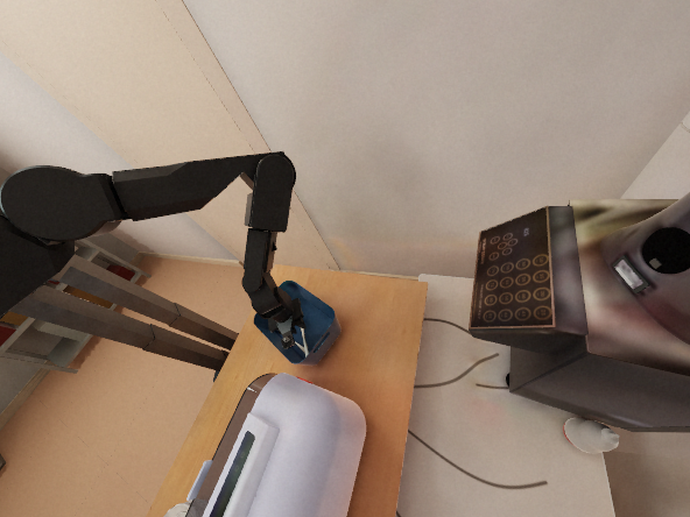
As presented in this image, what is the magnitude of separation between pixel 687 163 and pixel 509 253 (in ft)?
1.774

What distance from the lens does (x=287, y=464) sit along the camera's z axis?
338 mm

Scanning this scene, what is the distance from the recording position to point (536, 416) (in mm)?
573

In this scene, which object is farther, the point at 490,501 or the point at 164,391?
the point at 164,391

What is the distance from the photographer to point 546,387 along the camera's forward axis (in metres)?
0.454

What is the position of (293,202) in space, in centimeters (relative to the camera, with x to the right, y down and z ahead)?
(-27.2, -28.8, 120.8)

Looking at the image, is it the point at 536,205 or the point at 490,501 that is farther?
the point at 536,205

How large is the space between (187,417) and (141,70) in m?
1.873

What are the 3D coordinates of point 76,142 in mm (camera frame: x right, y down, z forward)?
(-1532, -656, 1276)

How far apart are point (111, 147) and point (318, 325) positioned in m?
1.512

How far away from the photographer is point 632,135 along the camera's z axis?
2.103 ft

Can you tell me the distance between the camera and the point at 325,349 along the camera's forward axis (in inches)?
27.01

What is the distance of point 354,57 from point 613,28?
0.536 meters

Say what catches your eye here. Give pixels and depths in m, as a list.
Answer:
- black appliance (560, 341): 0.335 m
- white bowl (175, 509): 0.518 m

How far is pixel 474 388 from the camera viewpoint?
634 millimetres

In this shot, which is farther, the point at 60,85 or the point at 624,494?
the point at 60,85

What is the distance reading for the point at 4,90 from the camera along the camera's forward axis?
3.539ft

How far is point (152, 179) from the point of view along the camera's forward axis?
16.64 inches
